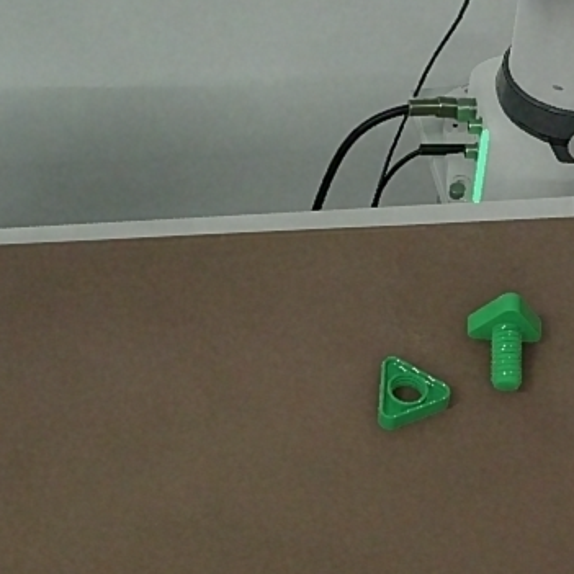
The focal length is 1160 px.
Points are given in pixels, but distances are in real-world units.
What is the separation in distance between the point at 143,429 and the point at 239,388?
2.78 inches

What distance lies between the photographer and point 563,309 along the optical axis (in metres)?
0.827

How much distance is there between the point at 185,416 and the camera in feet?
2.523

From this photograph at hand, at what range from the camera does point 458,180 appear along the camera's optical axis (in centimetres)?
107.8

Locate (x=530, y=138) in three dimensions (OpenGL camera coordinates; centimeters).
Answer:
(20.6, 12.6, -97.7)

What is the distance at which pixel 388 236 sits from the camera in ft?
2.872

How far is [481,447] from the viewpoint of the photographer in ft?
2.467

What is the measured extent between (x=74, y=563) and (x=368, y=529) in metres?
0.180

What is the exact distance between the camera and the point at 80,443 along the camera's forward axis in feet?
2.477

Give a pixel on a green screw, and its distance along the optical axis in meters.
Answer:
[511,329], 0.782 meters

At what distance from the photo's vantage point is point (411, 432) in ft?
2.492

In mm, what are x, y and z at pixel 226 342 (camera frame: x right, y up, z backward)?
(-42, -39, -809)

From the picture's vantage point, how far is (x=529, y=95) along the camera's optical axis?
0.951 metres

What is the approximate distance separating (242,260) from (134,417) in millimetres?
155

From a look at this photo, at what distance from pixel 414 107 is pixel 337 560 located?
50.7 cm
